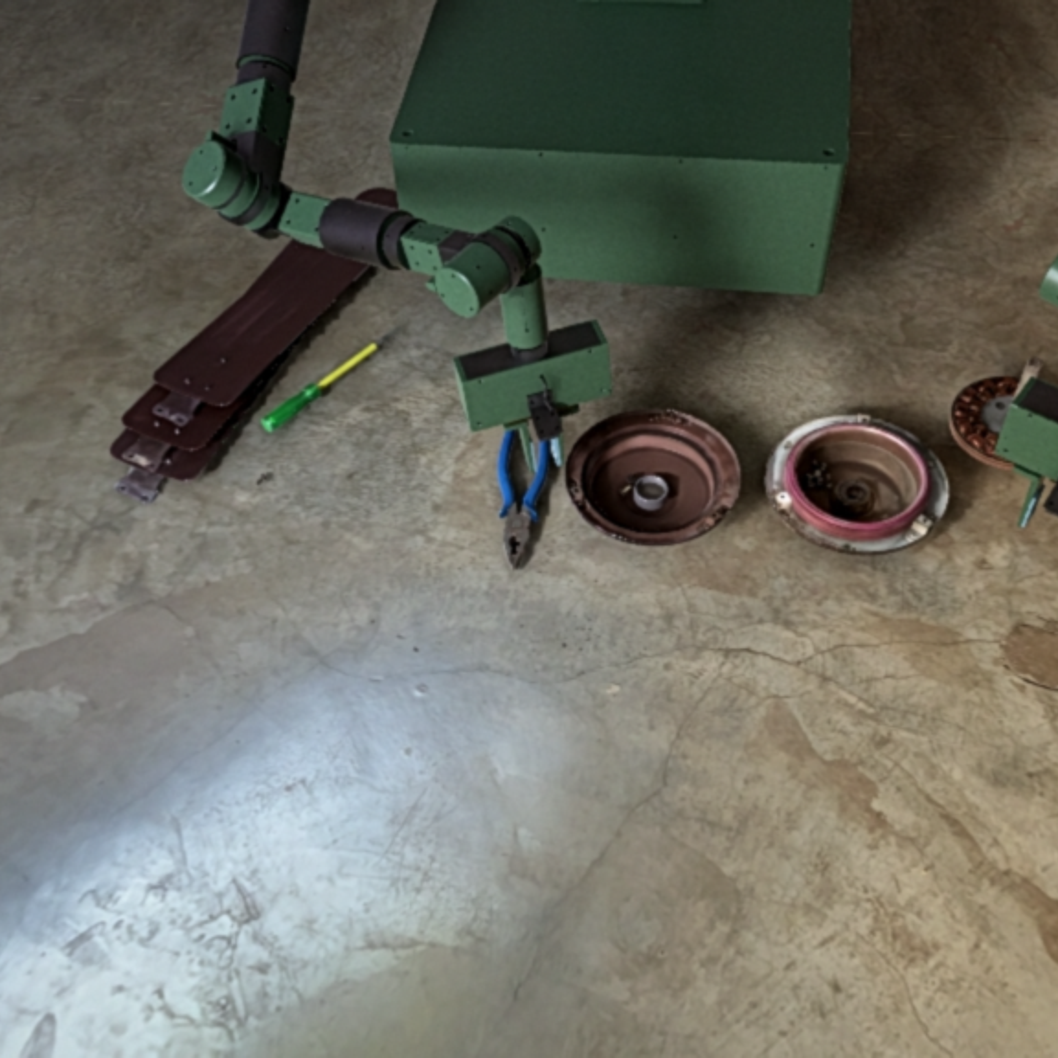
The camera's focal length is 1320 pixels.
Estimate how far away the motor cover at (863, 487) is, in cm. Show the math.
Physical size: about 19.3 cm
Edge pixels: (769, 456), (943, 514)
Size in the image = sqrt((943 - 769)^2 + (514 - 456)^2) = 183 px
Depth = focal length * physical size / size in the image = 1320 * 19.3 / 183 = 139.2 cm
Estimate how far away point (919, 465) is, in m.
1.431
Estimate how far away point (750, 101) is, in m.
1.499
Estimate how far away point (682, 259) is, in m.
1.565
